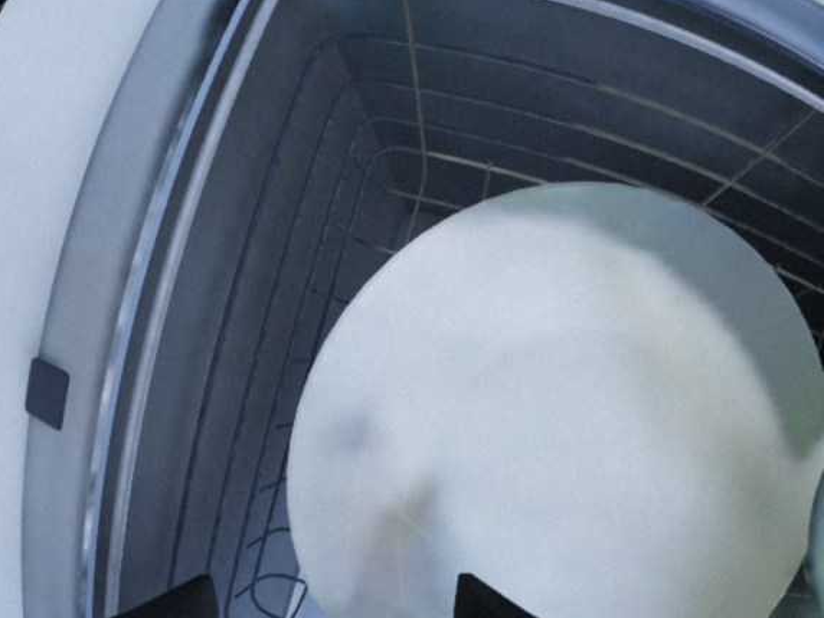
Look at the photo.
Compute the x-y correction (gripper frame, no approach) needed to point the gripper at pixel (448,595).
Right by 4.0 cm, then down by 4.3 cm.
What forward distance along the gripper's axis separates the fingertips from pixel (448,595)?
4.9 cm.
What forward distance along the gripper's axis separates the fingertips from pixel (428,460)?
6.5 cm.
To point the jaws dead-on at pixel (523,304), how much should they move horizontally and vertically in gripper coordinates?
Right by 6.3 cm, then up by 6.5 cm.
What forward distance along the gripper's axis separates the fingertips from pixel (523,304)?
6.6 cm.
